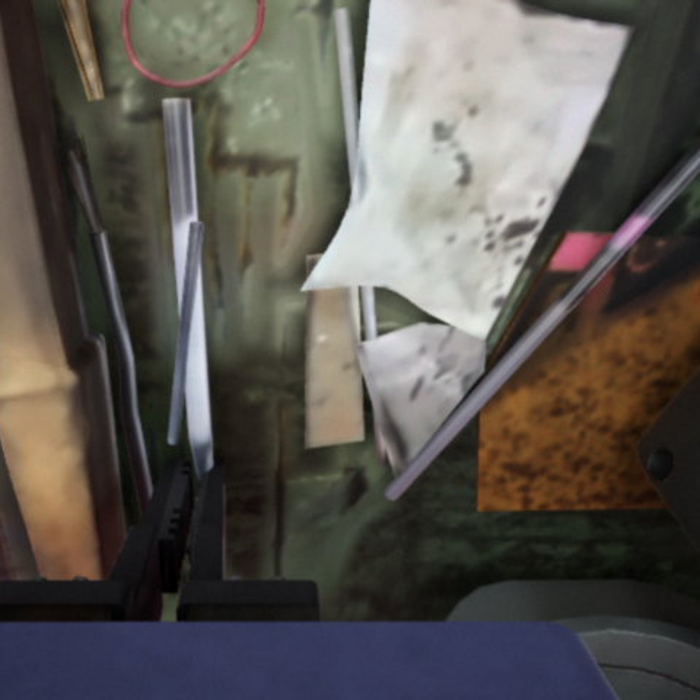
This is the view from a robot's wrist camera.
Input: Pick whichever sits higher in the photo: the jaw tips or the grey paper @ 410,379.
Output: The grey paper @ 410,379
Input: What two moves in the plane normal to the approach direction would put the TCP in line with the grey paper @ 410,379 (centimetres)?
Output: Right by 6.2 cm, then up by 3.1 cm
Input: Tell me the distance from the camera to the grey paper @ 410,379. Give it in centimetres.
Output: 17.4 cm
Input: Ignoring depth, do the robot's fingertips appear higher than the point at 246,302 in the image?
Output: No
